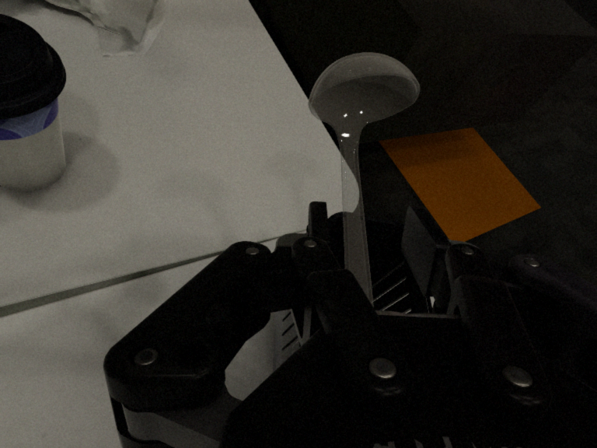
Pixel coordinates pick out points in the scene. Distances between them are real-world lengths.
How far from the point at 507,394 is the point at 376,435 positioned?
25 mm

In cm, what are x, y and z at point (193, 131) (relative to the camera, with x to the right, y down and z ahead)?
(-10.4, -9.2, 38.0)

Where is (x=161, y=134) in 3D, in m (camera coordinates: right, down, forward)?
(-0.131, -0.085, 0.365)

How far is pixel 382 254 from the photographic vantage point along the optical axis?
26.1cm

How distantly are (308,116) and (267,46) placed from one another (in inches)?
5.02

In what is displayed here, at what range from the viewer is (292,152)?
407 millimetres

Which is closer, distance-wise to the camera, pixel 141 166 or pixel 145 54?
pixel 141 166

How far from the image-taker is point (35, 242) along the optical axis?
0.277 metres

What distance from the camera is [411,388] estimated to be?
70 mm

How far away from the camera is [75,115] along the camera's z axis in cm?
34.7

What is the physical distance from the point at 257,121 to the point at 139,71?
13.3 centimetres

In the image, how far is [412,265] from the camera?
15.6cm

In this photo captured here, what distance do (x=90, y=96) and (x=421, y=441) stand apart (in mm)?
402

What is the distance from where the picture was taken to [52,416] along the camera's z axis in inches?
8.94

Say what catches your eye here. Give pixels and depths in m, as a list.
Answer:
- clear spoon [373,92]: 0.223 m

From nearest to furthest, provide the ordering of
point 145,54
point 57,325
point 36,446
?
point 36,446 → point 57,325 → point 145,54

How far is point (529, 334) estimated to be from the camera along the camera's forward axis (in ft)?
0.402

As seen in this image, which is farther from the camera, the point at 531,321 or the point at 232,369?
the point at 232,369
